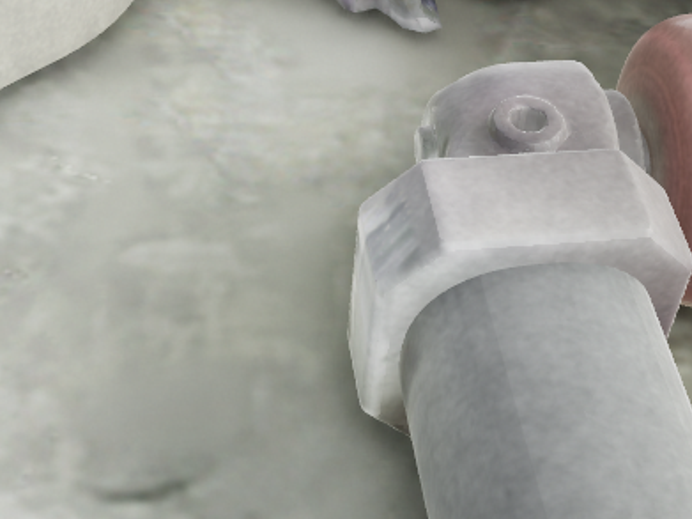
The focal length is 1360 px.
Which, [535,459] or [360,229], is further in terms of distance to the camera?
[360,229]

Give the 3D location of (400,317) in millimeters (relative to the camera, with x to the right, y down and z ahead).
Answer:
(11, 12, 283)

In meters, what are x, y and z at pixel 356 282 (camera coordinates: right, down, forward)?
(0.002, 0.005, 0.303)

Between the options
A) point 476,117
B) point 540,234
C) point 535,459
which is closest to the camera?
point 535,459

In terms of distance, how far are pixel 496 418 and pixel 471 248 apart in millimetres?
36

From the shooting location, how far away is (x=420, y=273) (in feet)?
0.898

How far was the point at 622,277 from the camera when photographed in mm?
280

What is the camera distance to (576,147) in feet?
0.990

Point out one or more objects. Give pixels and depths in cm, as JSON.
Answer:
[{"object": "grey angle grinder", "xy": [558, 457], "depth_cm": 24.6}]

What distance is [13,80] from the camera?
1.270 feet

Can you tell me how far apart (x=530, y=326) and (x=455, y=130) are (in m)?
0.061

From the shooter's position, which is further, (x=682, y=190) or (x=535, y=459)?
(x=682, y=190)

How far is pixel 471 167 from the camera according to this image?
28.4 centimetres

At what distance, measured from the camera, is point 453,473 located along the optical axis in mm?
258

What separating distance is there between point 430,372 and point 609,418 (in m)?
0.039

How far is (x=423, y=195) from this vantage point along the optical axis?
0.917 ft

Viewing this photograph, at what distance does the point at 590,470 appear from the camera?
0.801 ft

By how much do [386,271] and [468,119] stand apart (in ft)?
0.165
